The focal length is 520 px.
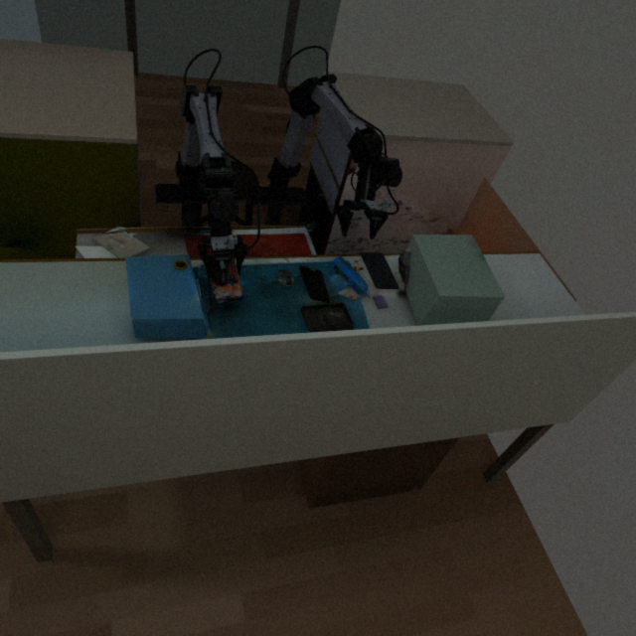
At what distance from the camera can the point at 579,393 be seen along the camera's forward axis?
5.099 ft

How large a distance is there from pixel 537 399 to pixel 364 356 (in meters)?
0.692

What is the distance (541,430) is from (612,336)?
57.6 cm

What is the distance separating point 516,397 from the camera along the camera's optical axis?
1.469m

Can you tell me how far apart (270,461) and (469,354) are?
59.5 centimetres

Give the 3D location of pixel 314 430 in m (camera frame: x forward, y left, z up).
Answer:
(1.320, 0.009, -0.287)

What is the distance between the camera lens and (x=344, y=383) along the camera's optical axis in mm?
1178

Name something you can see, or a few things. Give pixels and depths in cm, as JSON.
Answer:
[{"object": "black phone back plate", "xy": [380, 267], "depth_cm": 158.3}, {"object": "blue cylinder", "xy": [351, 279], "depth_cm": 148.0}, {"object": "black phone screen", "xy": [307, 273], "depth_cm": 149.4}, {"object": "flat white box", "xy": [126, 244], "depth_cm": 148.9}, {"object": "blue box", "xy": [151, 297], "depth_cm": 121.8}]

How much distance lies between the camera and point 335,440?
4.572 ft

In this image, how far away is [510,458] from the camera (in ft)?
6.375

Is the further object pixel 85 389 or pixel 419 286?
pixel 419 286

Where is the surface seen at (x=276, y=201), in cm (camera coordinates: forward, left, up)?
(178.4, 14.2, 40.1)

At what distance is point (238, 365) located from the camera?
1028mm

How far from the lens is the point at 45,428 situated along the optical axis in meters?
1.031

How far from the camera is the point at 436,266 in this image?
1420mm

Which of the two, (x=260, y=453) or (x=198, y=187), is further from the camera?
(x=198, y=187)

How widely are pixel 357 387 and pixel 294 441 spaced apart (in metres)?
0.257

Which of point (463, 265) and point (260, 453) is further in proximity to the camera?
point (463, 265)
